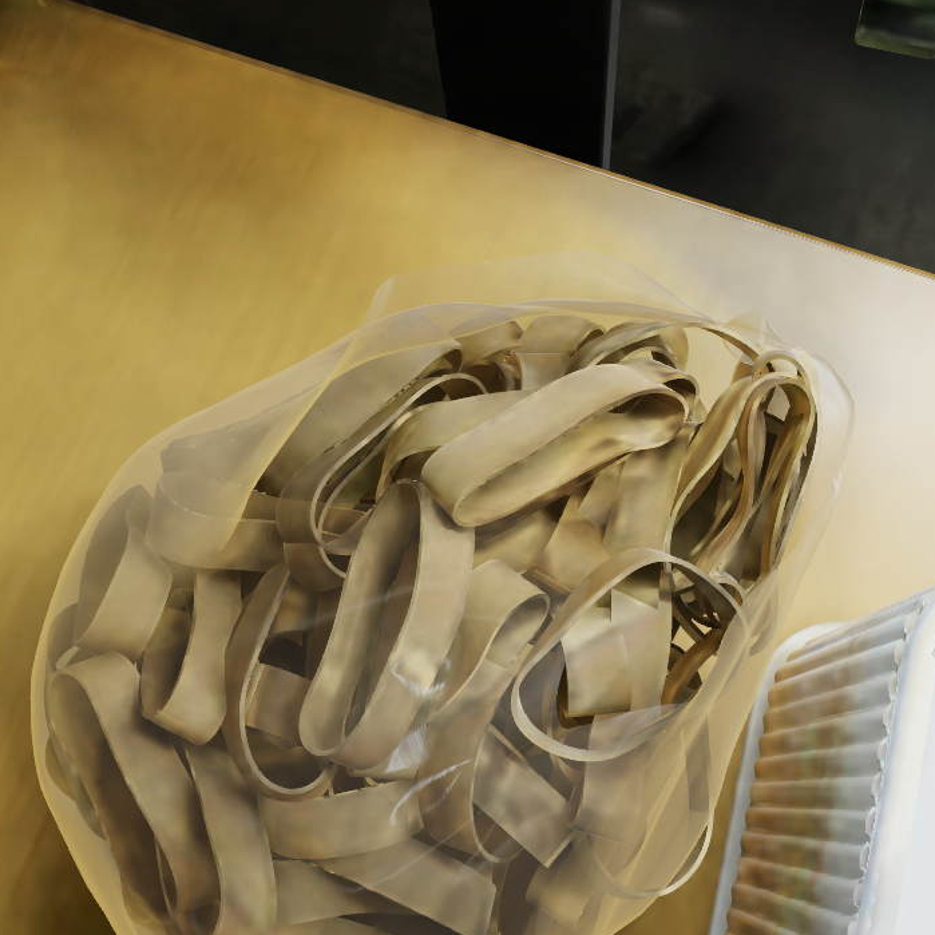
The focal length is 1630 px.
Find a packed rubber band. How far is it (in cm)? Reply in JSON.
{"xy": [516, 475], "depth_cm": 32.4}
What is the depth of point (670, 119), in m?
1.286
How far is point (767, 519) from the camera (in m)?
0.342
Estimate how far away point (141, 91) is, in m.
0.513
